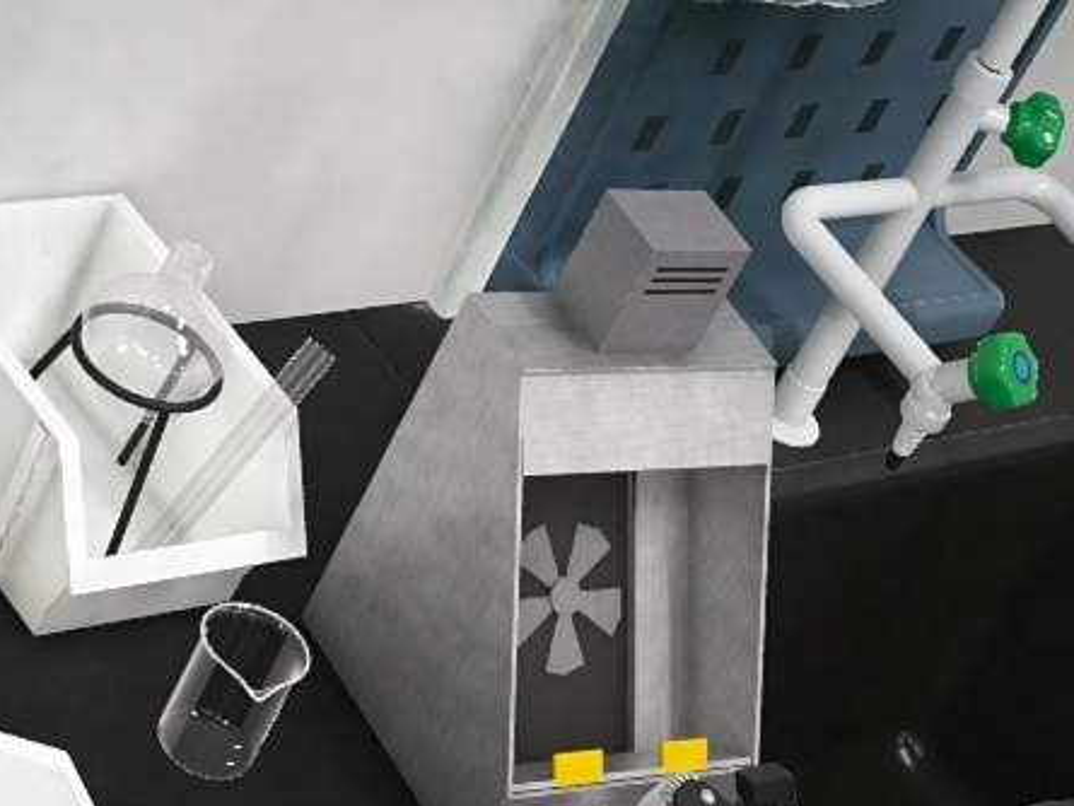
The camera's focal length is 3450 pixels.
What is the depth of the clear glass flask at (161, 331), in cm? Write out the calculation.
True size ≈ 6.9 cm
Edge pixels: (131, 272), (196, 397)
Size in pixels = √((196 - 131)² + (397 - 272)²) = 141 px
Depth = focal length · true size / size in pixels = 3450 · 6.9 / 141 = 168.8 cm
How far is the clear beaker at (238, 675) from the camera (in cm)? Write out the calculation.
True size ≈ 8.6 cm
Edge pixels: (191, 771), (270, 613)
Size in pixels = √((270 - 191)² + (771 - 613)²) = 177 px
Depth = focal length · true size / size in pixels = 3450 · 8.6 / 177 = 167.6 cm
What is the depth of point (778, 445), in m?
2.136
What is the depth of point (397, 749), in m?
1.755
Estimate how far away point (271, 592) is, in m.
1.822
